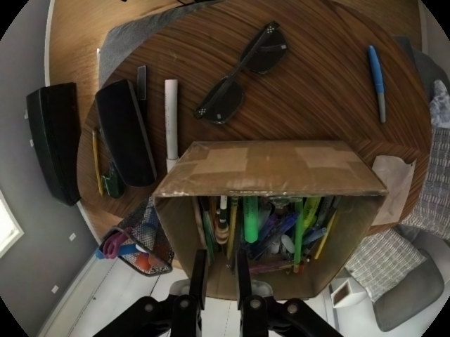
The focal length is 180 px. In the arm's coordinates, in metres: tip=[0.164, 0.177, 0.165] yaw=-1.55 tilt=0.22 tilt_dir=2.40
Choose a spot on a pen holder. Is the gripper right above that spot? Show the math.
Pen holder: at (164, 262)
Spot straight below the gripper: (237, 178)
Gap right in the image ≈ -0.077 m
Gap up in the image ≈ -0.083 m
Image right, in the arm's axes = (cos(yaw), sin(yaw)) = (cos(-1.55), sin(-1.55)) = (0.021, -1.000)
Image up, in the arm's axes = (-sin(yaw), cos(yaw)) = (1.000, 0.021)
Move = gap right × image right + gap up × image up = -0.077 × (0.021, -1.000) + (-0.083) × (1.000, 0.021) = (-0.085, 0.075) m
New position = tip + move = (0.164, 0.177) + (-0.085, 0.075) = (0.079, 0.252) m
Distance to move = √((-0.085)² + 0.075²) = 0.113 m
Lined up (within 0.02 m)? 0.113 ≥ 0.02, so no
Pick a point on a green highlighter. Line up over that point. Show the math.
Green highlighter: at (248, 221)
Spot straight below the gripper: (237, 178)
Gap right in the image ≈ 0.019 m
Gap up in the image ≈ -0.046 m
Image right, in the arm's axes = (cos(yaw), sin(yaw)) = (cos(-1.55), sin(-1.55)) = (0.021, -1.000)
Image up, in the arm's axes = (-sin(yaw), cos(yaw)) = (1.000, 0.021)
Move = gap right × image right + gap up × image up = 0.019 × (0.021, -1.000) + (-0.046) × (1.000, 0.021) = (-0.046, -0.020) m
New position = tip + move = (0.164, 0.177) + (-0.046, -0.020) = (0.118, 0.157) m
Distance to move = √((-0.046)² + (-0.020)²) = 0.050 m
Lined up to begin with (within 0.02 m)? 0.050 ≥ 0.02, so no
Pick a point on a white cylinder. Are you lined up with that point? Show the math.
White cylinder: at (173, 114)
Spot straight below the gripper: (237, 178)
Gap right in the image ≈ -0.079 m
Gap up in the image ≈ 0.072 m
Image right, in the arm's axes = (cos(yaw), sin(yaw)) = (cos(-1.55), sin(-1.55)) = (0.021, -1.000)
Image up, in the arm's axes = (-sin(yaw), cos(yaw)) = (1.000, 0.021)
Move = gap right × image right + gap up × image up = -0.079 × (0.021, -1.000) + 0.072 × (1.000, 0.021) = (0.070, 0.081) m
New position = tip + move = (0.164, 0.177) + (0.070, 0.081) = (0.234, 0.258) m
Distance to move = √(0.070² + 0.081²) = 0.107 m
Lined up (within 0.02 m)? 0.107 ≥ 0.02, so no
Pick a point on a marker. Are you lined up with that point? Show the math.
Marker: at (380, 95)
Spot straight below the gripper: (237, 178)
Gap right in the image ≈ 0.174 m
Gap up in the image ≈ 0.120 m
Image right, in the arm's axes = (cos(yaw), sin(yaw)) = (cos(-1.55), sin(-1.55)) = (0.021, -1.000)
Image up, in the arm's axes = (-sin(yaw), cos(yaw)) = (1.000, 0.021)
Move = gap right × image right + gap up × image up = 0.174 × (0.021, -1.000) + 0.120 × (1.000, 0.021) = (0.124, -0.171) m
New position = tip + move = (0.164, 0.177) + (0.124, -0.171) = (0.288, 0.006) m
Distance to move = √(0.124² + (-0.171)²) = 0.211 m
Lined up (within 0.02 m)? 0.211 ≥ 0.02, so no
